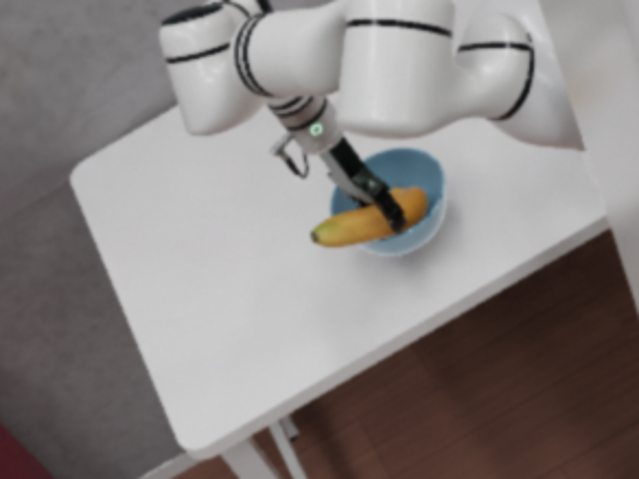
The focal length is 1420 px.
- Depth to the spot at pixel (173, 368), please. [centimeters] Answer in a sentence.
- The spot at pixel (173, 368) appears at a camera distance of 178 centimetres.
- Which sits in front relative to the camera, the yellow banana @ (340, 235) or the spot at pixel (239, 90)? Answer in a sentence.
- Comparing how far the yellow banana @ (340, 235) and the spot at pixel (239, 90) are from the camera, the nearer is the spot at pixel (239, 90).
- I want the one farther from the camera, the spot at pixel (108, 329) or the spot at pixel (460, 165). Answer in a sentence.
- Between the spot at pixel (108, 329) and the spot at pixel (460, 165), the object deeper in the scene is the spot at pixel (108, 329).
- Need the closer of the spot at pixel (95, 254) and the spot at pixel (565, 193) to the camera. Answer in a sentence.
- In the depth comparison of the spot at pixel (95, 254) and the spot at pixel (565, 193), the closer one is the spot at pixel (565, 193).
